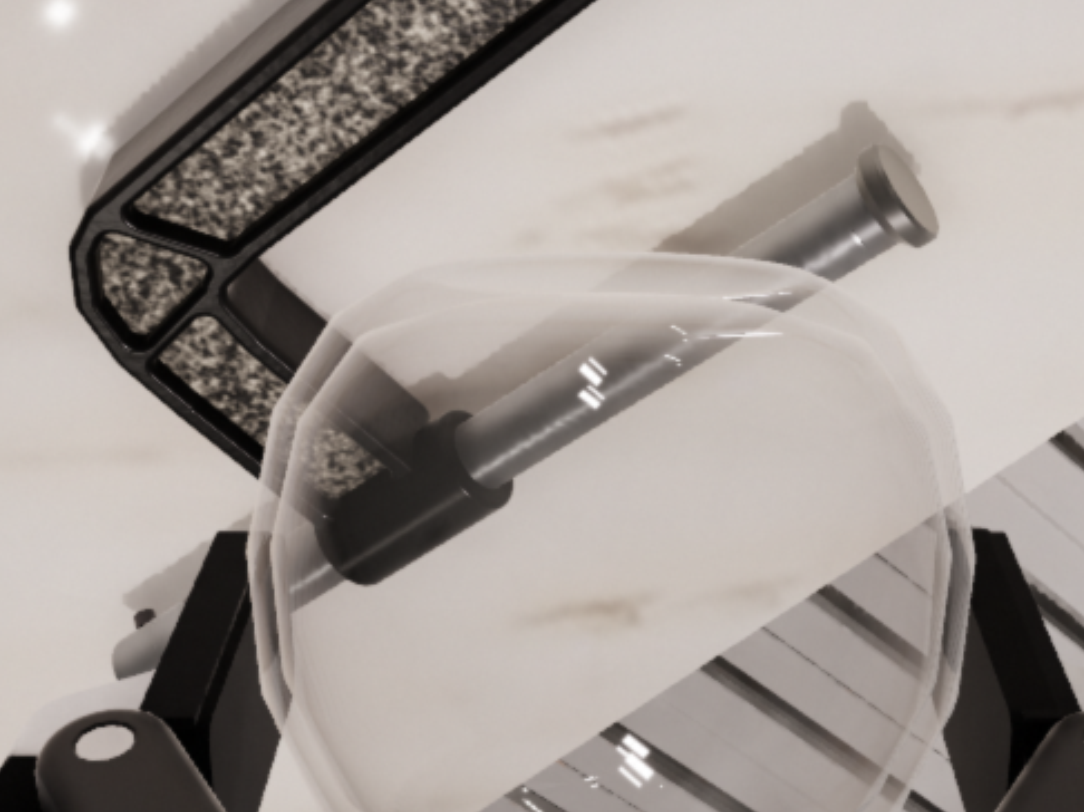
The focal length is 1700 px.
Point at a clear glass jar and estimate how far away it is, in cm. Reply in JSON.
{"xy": [451, 507], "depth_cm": 14.9}
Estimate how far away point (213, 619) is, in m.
0.172
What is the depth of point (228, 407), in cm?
42.3
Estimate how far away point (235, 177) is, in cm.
38.4
